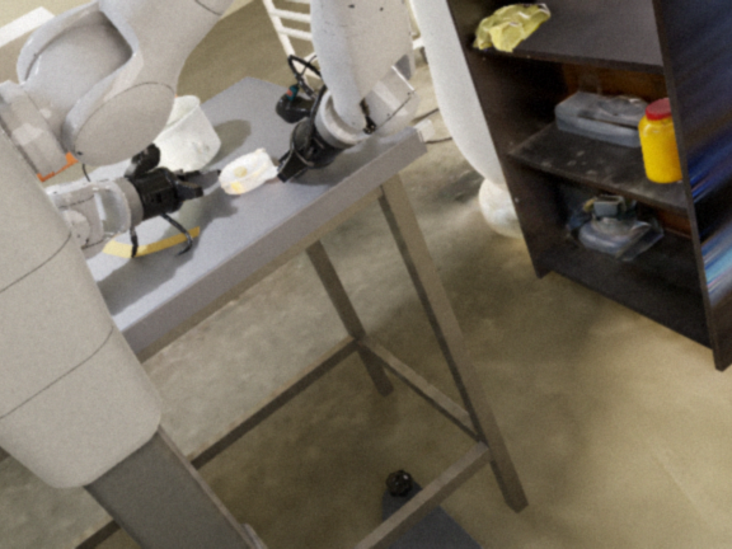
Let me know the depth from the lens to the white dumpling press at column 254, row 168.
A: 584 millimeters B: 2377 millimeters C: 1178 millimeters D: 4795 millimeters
C
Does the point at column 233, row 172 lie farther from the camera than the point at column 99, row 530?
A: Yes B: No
B
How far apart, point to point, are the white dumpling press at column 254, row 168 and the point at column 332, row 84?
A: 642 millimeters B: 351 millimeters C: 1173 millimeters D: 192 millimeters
B
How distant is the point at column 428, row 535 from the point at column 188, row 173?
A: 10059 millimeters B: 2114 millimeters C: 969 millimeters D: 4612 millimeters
C
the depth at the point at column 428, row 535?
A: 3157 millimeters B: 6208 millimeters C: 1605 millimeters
C
